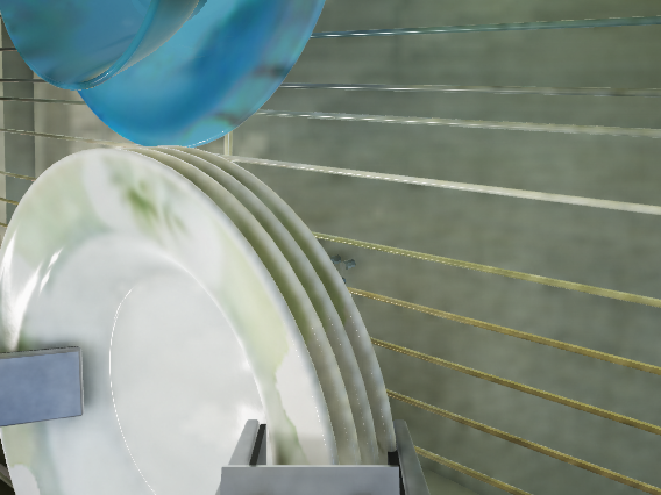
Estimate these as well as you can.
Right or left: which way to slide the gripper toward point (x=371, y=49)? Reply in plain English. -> To grasp point (x=371, y=49), the jaws have to slide right.
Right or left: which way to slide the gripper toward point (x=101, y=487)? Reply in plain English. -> To grasp point (x=101, y=487), the jaws have to slide left.
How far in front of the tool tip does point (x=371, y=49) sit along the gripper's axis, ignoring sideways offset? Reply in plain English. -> In the gripper's forward direction, the gap from the tips to point (x=371, y=49) measures 0.144 meters.
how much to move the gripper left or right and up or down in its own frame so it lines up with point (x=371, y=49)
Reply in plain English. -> Aligning the claw with point (x=371, y=49) in the gripper frame takes 0.022 meters right and 0.151 meters up.
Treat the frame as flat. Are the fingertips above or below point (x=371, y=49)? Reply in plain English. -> In the frame, the fingertips are below point (x=371, y=49).
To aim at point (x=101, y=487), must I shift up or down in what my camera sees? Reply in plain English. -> From the wrist cam's viewpoint, getting the tool on point (x=101, y=487) means going down.
